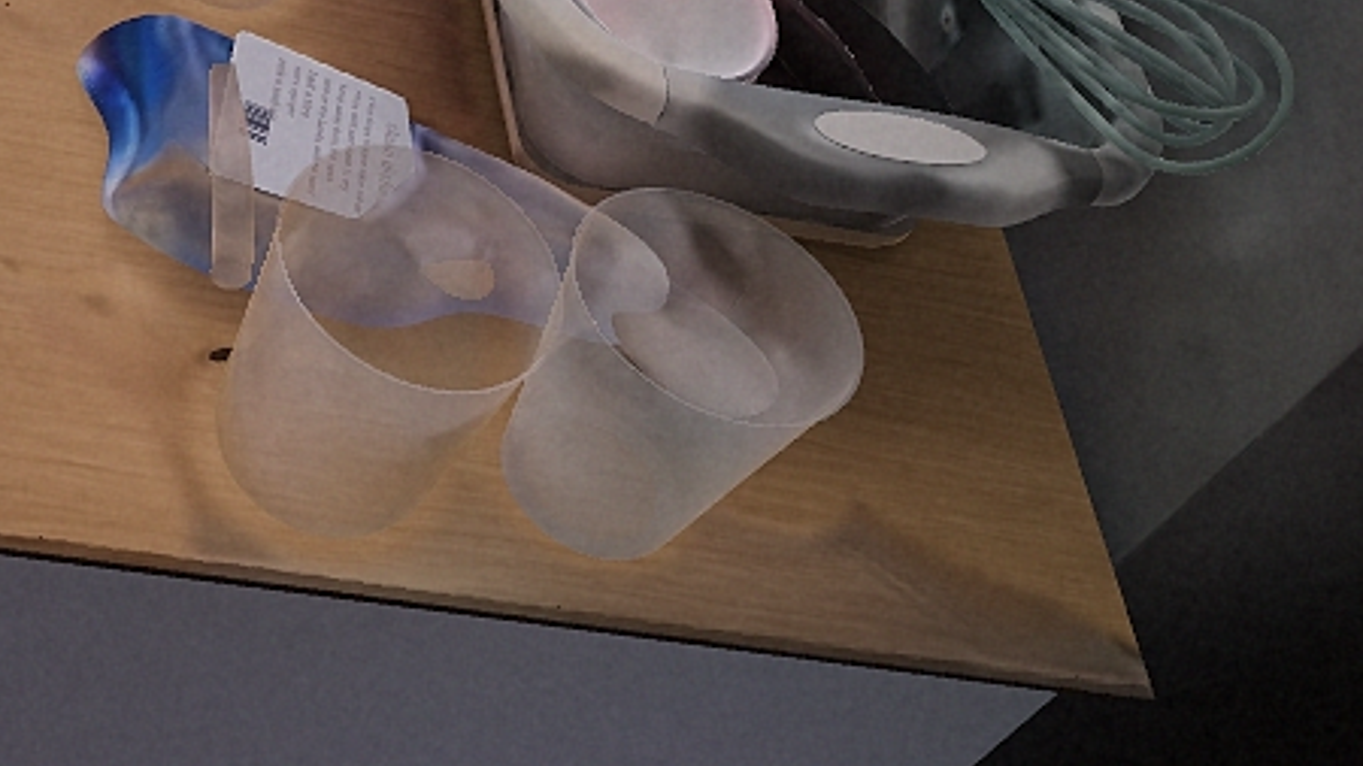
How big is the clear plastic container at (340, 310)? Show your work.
Physical span ~ 13.1 cm
Edge pixels: (329, 538), (455, 160)
Apparent span = sqrt((455 - 329)**2 + (538 - 160)**2) = 398 px
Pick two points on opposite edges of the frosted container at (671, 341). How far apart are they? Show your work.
Physical span ~ 12.9 cm
Edge pixels: (502, 473), (797, 245)
Apparent span = sqrt((797 - 502)**2 + (473 - 245)**2) = 373 px
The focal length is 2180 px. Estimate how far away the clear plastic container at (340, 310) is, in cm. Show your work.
Depth = focal length * physical span / apparent span = 2180 * 13.1 / 398 = 71.8 cm
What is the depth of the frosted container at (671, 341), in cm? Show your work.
Depth = focal length * physical span / apparent span = 2180 * 12.9 / 373 = 75.4 cm
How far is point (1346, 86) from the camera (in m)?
0.80
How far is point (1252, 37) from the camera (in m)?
0.85
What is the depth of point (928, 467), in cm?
85.5
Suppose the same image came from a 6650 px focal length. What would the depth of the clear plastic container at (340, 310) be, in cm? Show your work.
Depth = focal length * physical span / apparent span = 6650 * 13.1 / 398 = 218.9 cm
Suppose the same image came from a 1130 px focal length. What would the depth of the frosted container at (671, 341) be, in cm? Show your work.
Depth = focal length * physical span / apparent span = 1130 * 12.9 / 373 = 39.1 cm
